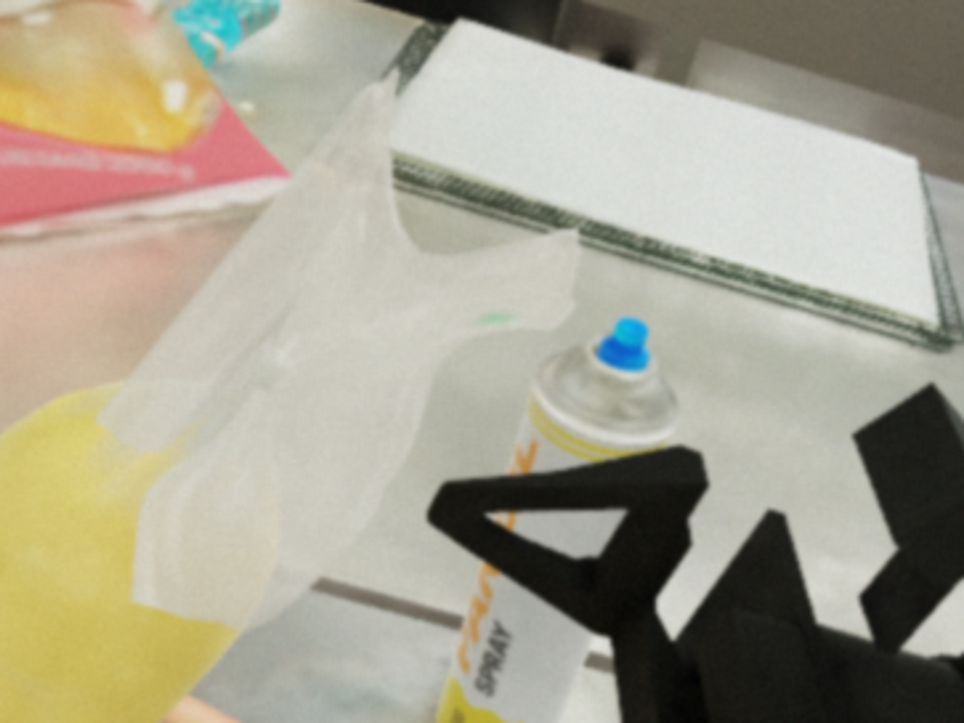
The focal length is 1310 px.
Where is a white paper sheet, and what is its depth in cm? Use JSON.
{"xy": [800, 229], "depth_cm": 127.9}
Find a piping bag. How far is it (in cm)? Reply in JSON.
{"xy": [107, 559], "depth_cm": 28.2}
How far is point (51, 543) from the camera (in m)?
0.282
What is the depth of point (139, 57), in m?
1.010
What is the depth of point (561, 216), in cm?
117.8
